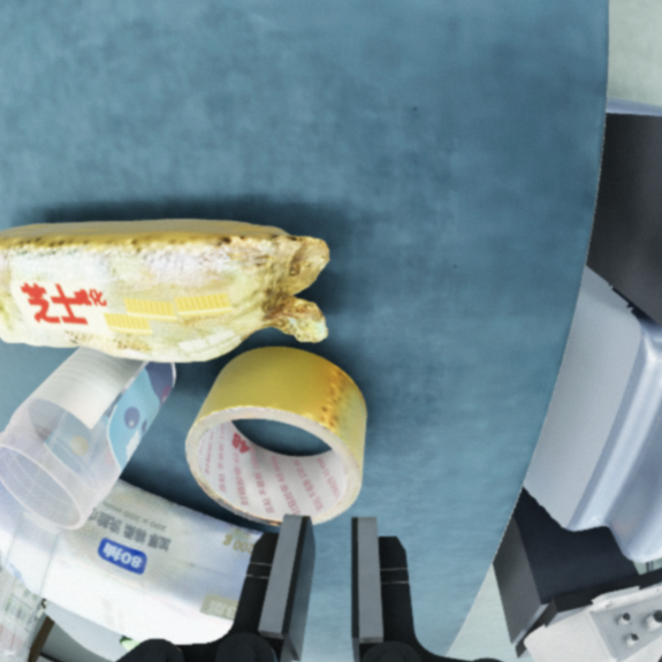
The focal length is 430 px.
Say the depth of the yellow snack pack @ (x=175, y=295).
=> 16.1 cm.
Say the depth of the surface at (x=442, y=550).
=> 31.8 cm.
Say the depth of the surface at (x=259, y=446).
=> 26.9 cm.
